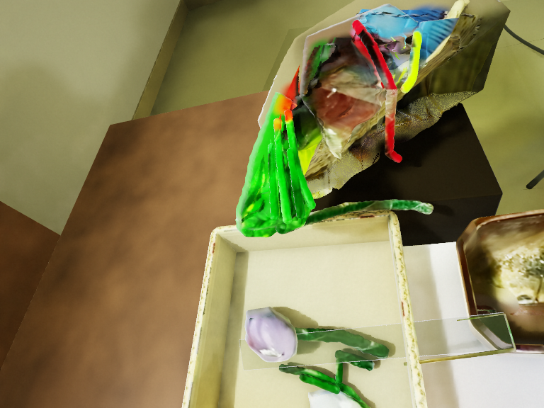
Seen from the camera, the lilac craft flower at <262, 329> lies at a depth of 36 cm.
From where the picture was taken, the spot at pixel <10, 239> is about 63 cm away.
In this photo, of the spot at pixel <233, 121> and the spot at pixel <197, 210>, the more distant one is the spot at pixel <233, 121>.
In this image, the depth of the spot at pixel <34, 366> is roughly 49 cm.
Looking at the spot at pixel <529, 88> and the spot at pixel <355, 17>, the one further back is the spot at pixel <529, 88>.
From where the picture was taken, the spot at pixel <331, 65> is about 32 cm away.
The Euclidean distance from the spot at pixel <10, 239> to the lilac craft flower at <262, 329> measures 53 cm.
